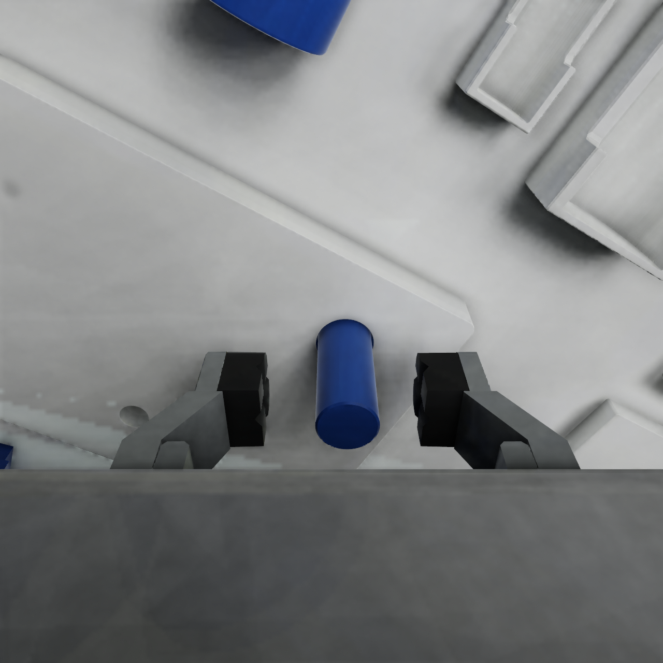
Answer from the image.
Need depth of the spot at pixel <327, 187> from the camera. Answer in a sentence. Answer: Along the camera's viewing axis, the spot at pixel <327, 187> is 15.7 centimeters out.
Give an estimate of the distance between the blue short cylinder near <354, 362> and the spot at pixel <512, 359>. Answer in a sentence. Answer: The vector from the blue short cylinder near <354, 362> to the spot at pixel <512, 359> has a length of 6.7 centimeters.
Is it the blue short cylinder near <354, 362> or the spot at pixel <512, 359> that's closer to the camera? Answer in a sentence. Answer: Between the blue short cylinder near <354, 362> and the spot at pixel <512, 359>, the one closer to the camera is the blue short cylinder near <354, 362>.
Which is closer: the spot at pixel <485, 250>, the spot at pixel <162, 153>? Answer in a sentence. Answer: Between the spot at pixel <485, 250> and the spot at pixel <162, 153>, the one closer to the camera is the spot at pixel <162, 153>.
what is distance of the spot at pixel <197, 391> to the camera
Tell me briefly. Answer: The depth of the spot at pixel <197, 391> is 12.9 centimeters.
Please tell me the depth of the spot at pixel <523, 13> as seen from the camera. Answer in a sentence. Answer: Measured from the camera, the spot at pixel <523, 13> is 13.1 centimeters away.
20 centimeters — is the spot at pixel <245, 85> closer than that to the camera? Answer: Yes
